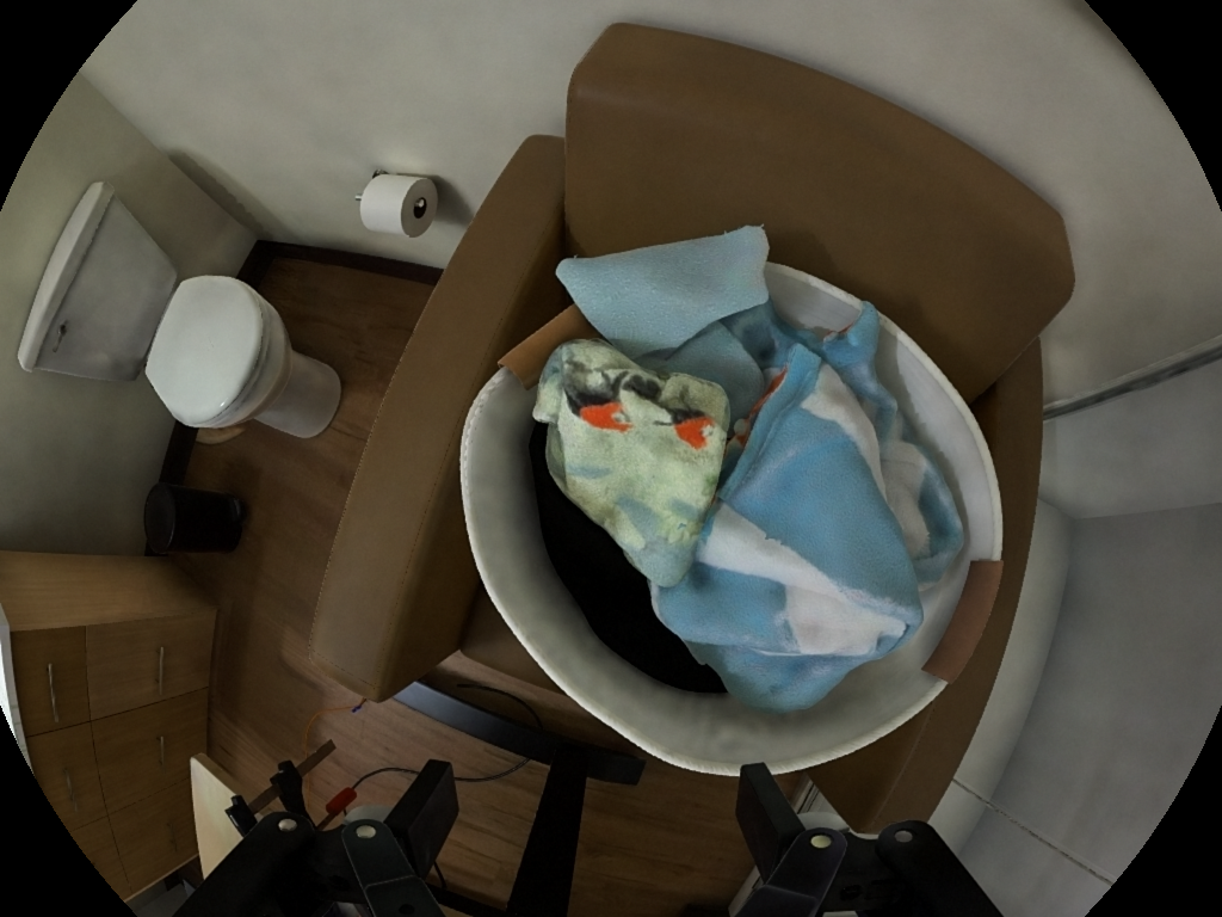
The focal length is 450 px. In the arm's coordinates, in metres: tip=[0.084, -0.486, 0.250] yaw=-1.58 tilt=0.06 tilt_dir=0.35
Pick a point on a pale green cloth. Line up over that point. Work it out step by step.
Pale green cloth: pixel (668, 463)
Going straight down, the gripper lands at: (613, 609)
Offset right in the image ≈ 0.040 m
Offset up in the image ≈ 0.126 m
Image right, in the arm's axes = (cos(yaw), sin(yaw)) = (cos(-1.58), sin(-1.58)) = (-0.009, -1.000)
Image up, in the arm's axes = (-sin(yaw), cos(yaw)) = (1.000, -0.009)
Move = offset right × image right + offset up × image up = 0.040 × (-0.009, -1.000) + 0.126 × (1.000, -0.009) = (0.126, -0.041) m
Target = tip + move = (0.084, -0.486) + (0.126, -0.041) = (0.210, -0.527) m
Distance to move = √(0.126² + (-0.041)²) = 0.133 m
Lined up before moving (within 0.02 m)? 0.133 ≥ 0.02, so no
